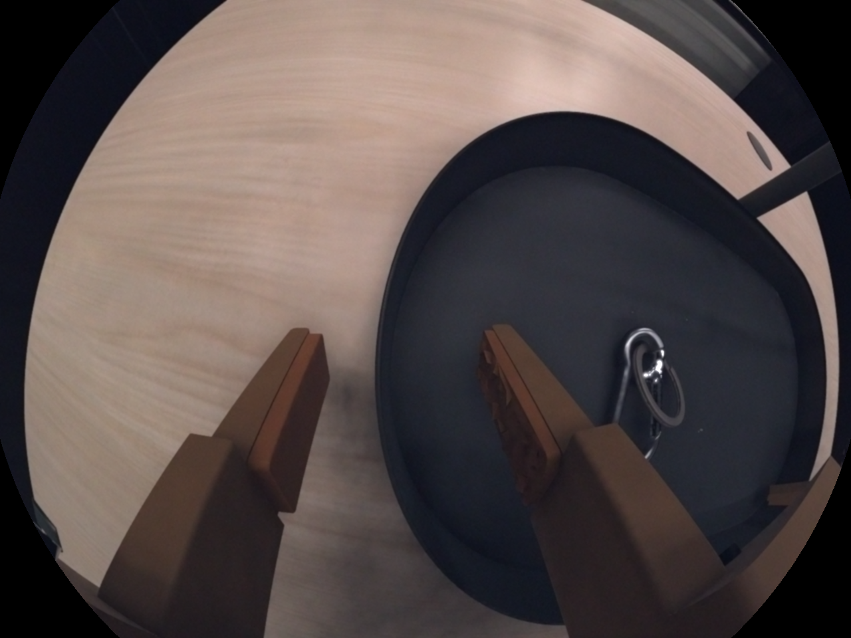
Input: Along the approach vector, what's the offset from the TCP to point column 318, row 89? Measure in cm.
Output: 8.0
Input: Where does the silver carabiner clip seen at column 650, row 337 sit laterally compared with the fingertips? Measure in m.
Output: 0.079 right
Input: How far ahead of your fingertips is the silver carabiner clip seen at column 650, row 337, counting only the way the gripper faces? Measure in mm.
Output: 8
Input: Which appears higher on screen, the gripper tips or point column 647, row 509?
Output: the gripper tips
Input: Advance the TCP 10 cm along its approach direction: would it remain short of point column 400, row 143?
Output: nope
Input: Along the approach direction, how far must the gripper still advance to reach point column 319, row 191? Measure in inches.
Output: 1.9
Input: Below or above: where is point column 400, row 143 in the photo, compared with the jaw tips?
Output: above
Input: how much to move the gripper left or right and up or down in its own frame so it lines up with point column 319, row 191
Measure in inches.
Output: 1.0 left, 1.4 up
